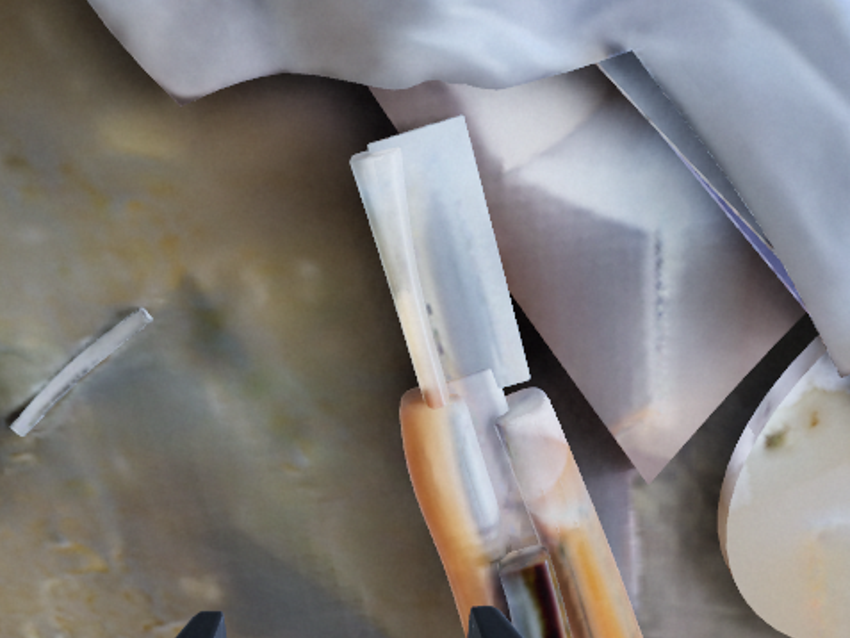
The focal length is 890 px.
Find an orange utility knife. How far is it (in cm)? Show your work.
Pixel: (496, 548)
Edge pixels: (421, 511), (573, 459)
Apparent size = √((573 - 421)² + (511 - 459)²) = 161 px
True size ≈ 2.9 cm
Depth = focal length · true size / apparent size = 890 · 2.9 / 161 = 16.0 cm
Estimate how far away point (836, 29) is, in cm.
11.9
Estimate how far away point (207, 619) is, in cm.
10.0
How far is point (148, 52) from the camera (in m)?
0.134
